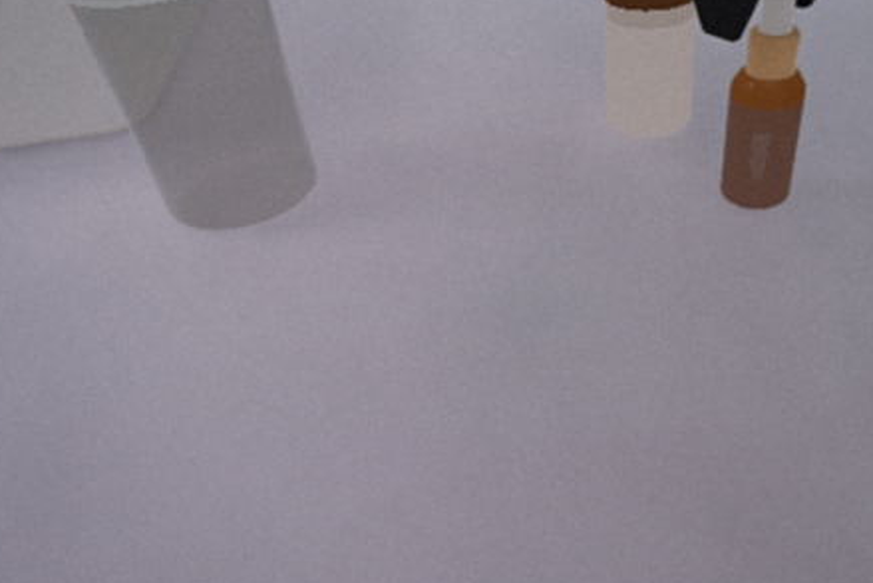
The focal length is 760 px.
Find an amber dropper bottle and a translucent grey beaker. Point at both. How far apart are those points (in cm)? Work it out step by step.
Amber dropper bottle: at (766, 84), depth ≈ 27.4 cm
Translucent grey beaker: at (207, 24), depth ≈ 27.1 cm
Difference across the image ≈ 20.1 cm
Depth difference = 27.4 - 27.1 = 0.3 cm
Distance = sqrt(difference across the image^2 + depth difference^2) = sqrt(20.1^2 + 0.3^2) = 20.1 cm
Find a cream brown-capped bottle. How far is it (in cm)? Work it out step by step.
Pixel: (657, 76)
Opposite edges: (651, 10), (651, 137)
Apparent size = 137 - 10 = 127 px
Actual size ≈ 5.7 cm
Depth = focal length * actual size / apparent size = 760 * 5.7 / 127 = 34.1 cm
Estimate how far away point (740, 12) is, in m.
0.237
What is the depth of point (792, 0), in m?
0.260
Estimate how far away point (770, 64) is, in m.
0.271
